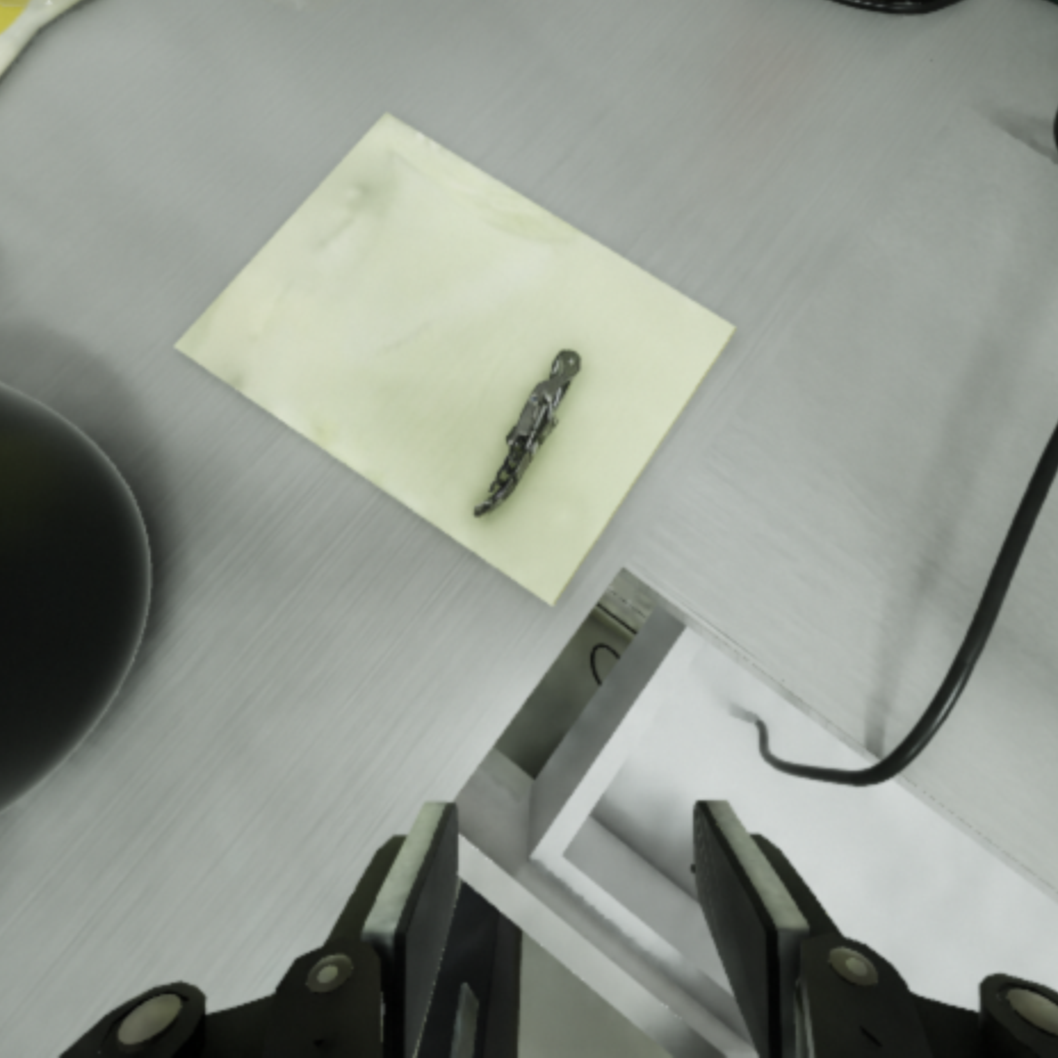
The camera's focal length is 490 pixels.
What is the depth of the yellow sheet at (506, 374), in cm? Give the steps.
Actual size ~ 27.8 cm
Opposite edges: (282, 225), (644, 467)
Apparent size = sqrt((644 - 282)**2 + (467 - 225)**2) = 435 px
Depth = focal length * actual size / apparent size = 490 * 27.8 / 435 = 31.3 cm
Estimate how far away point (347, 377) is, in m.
0.297
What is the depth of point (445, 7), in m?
0.352
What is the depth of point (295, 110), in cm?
33.3
